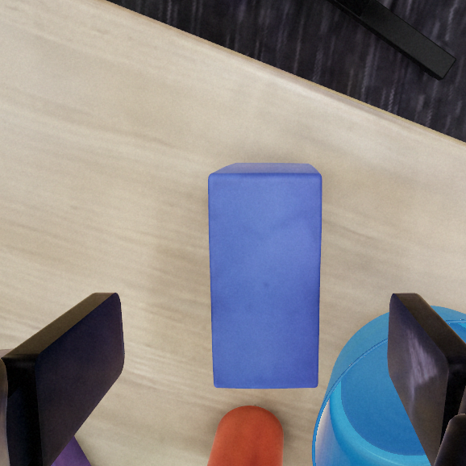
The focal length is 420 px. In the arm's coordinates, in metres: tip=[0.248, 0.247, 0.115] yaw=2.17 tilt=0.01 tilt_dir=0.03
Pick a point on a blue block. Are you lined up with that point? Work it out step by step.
Blue block: pixel (267, 239)
Going straight down, the gripper lands at: (262, 290)
Error right in the picture ~ 0.002 m
Error up in the picture ~ 0.017 m
Picture right, in the arm's axes = (cos(yaw), sin(yaw)) = (cos(2.17), sin(2.17)) = (-0.564, 0.826)
Picture up, in the arm's axes = (-sin(yaw), cos(yaw)) = (-0.826, -0.564)
Move = error right * picture right + error up * picture up = 0.002 * (-0.564, 0.826) + 0.017 * (-0.826, -0.564) = (-0.015, -0.008) m
Target = tip + move = (0.248, 0.247) + (-0.015, -0.008) = (0.233, 0.239) m
Length of the move = sqrt((-0.015)**2 + (-0.008)**2) = 0.017 m
Lined up (within 0.02 m)? 0.017 < 0.02, so yes
